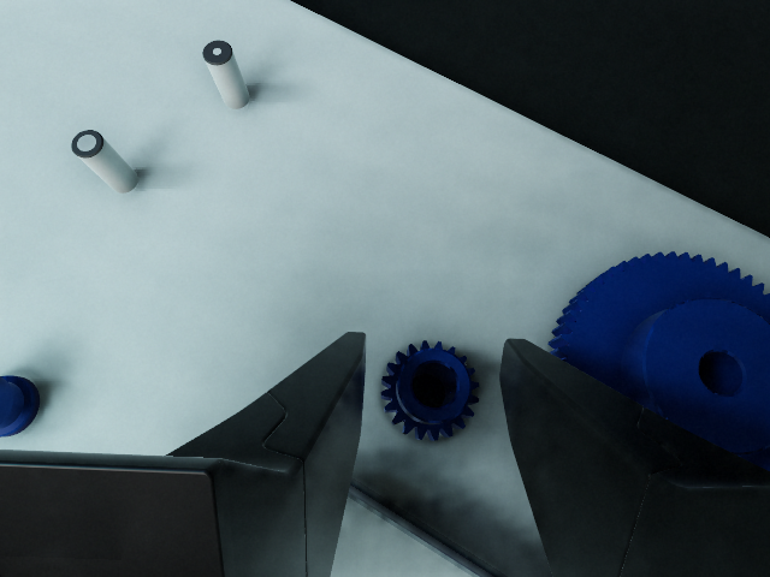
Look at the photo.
1. Given the wrist camera frame, should the end effector be moved up or down to point directly at the spot at <659, 17>?
Go up.
2. Compared with the jaws, is the spot at <28, 369> on the left or the right?
Left for the spot at <28, 369>.
3. Relative to the hand, does the spot at <659, 17> fall on the left or right?
Should be right.
4. So if I just push forward from here, do I pass within 0.02m of the spot at <473, 156>?
No
5. Vertically, in the gripper's view, how far is the spot at <28, 369> from the jaws' center line?
Looks like 0.011m down.
